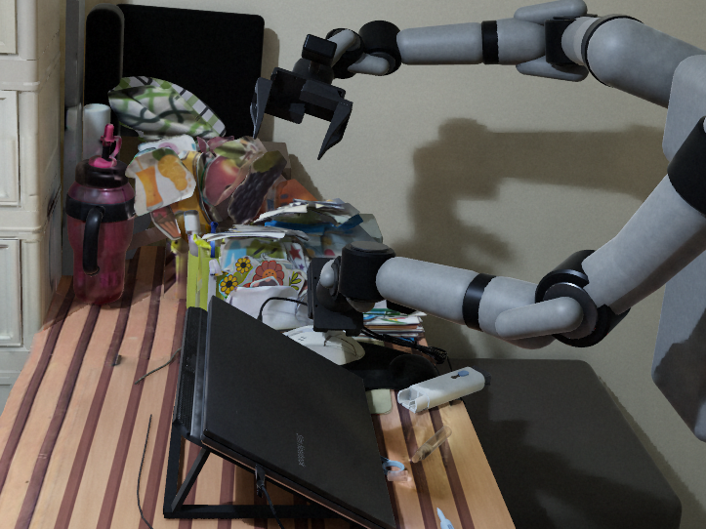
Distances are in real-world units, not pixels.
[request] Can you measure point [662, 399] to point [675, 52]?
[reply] 1.05 m.
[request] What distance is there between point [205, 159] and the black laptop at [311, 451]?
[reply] 0.61 m.
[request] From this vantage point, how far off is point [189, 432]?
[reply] 1.17 m.
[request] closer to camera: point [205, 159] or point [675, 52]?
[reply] Point [675, 52].
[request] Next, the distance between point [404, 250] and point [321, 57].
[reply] 0.60 m.
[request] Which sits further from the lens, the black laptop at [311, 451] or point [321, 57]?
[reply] Point [321, 57].
